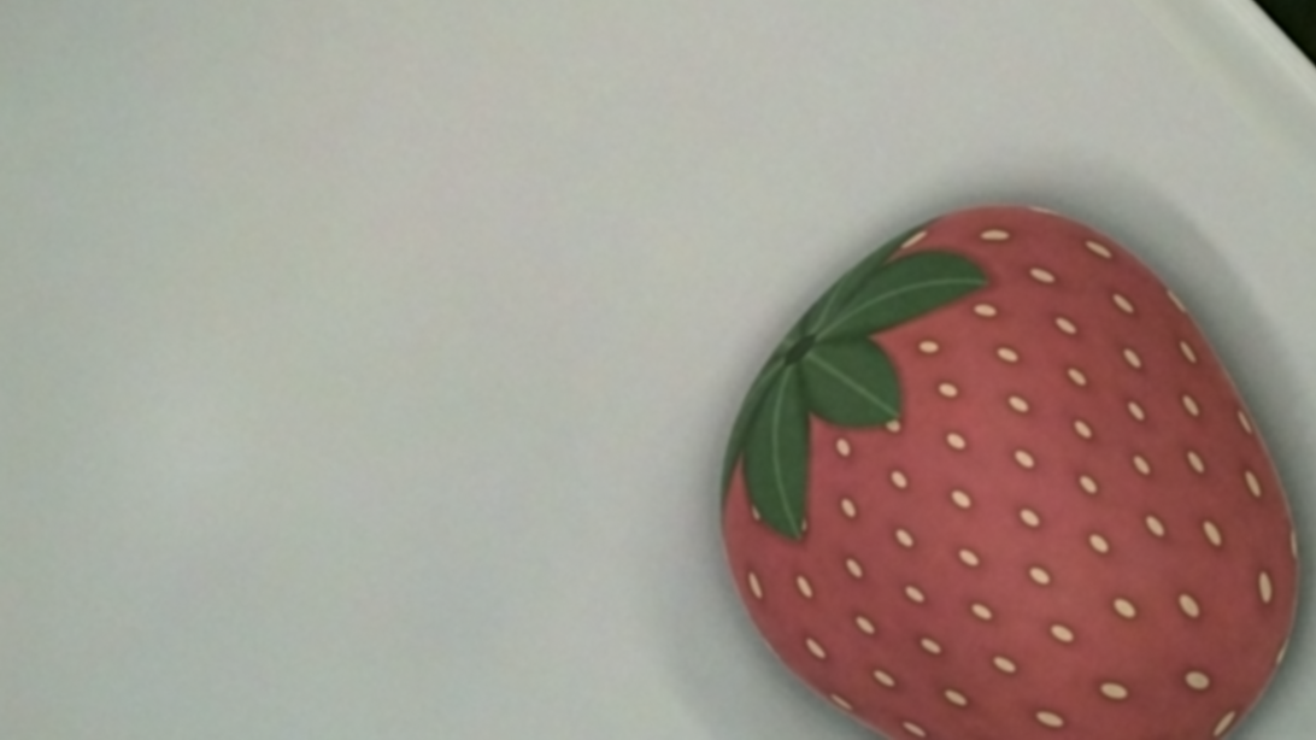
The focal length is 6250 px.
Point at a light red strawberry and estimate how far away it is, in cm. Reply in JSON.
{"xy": [928, 544], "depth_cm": 60.0}
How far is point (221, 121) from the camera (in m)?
0.663
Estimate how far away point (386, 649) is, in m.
0.648
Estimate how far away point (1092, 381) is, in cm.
60.5
